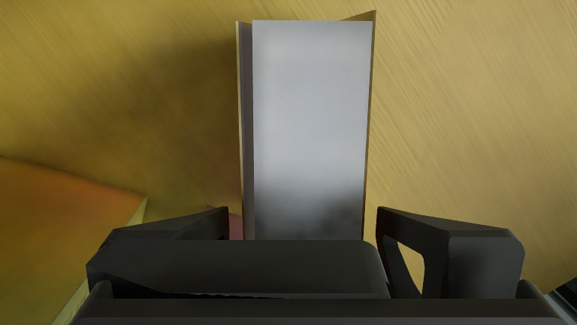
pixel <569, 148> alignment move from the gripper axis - right by 25.4 centimeters, down by 4.9 centimeters
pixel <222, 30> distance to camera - 40.4 centimeters
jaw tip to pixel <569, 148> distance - 34.8 centimeters
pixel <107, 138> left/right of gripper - left
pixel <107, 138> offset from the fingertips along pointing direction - 23.1 centimeters
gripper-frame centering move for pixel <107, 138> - left by 17.1 centimeters, down by 3.8 centimeters
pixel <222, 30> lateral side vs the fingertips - left
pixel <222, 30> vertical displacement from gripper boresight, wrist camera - up by 5.6 centimeters
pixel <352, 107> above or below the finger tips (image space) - above
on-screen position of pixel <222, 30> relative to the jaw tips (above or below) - above
